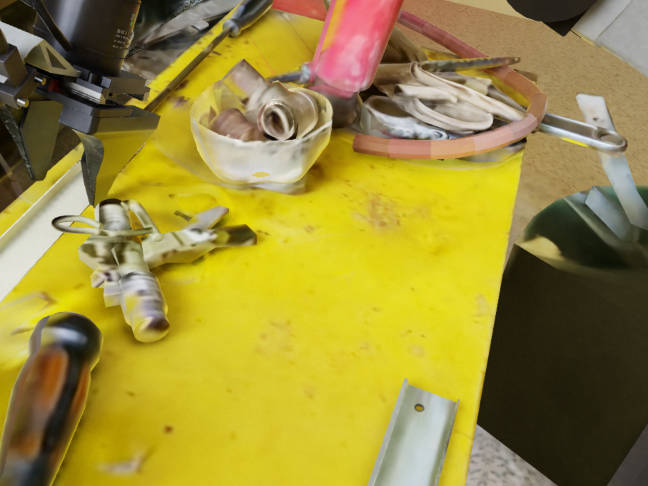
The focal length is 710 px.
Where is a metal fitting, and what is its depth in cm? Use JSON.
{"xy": [128, 273], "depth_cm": 44.9}
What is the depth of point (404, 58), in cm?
73.2
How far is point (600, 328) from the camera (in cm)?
86.7
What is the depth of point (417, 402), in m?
0.434
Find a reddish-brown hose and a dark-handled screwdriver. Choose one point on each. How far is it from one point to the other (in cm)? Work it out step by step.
Reddish-brown hose: at (502, 73), depth ≈ 76.5 cm
Dark-handled screwdriver: at (75, 340), depth ≈ 39.3 cm
Difference across the image ≈ 39.5 cm
Depth difference = 76.5 - 39.3 = 37.2 cm
Distance = √(difference across the image² + depth difference²) = √(39.5² + 37.2²) = 54.3 cm
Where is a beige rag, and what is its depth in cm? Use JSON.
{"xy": [448, 100], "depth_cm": 63.2}
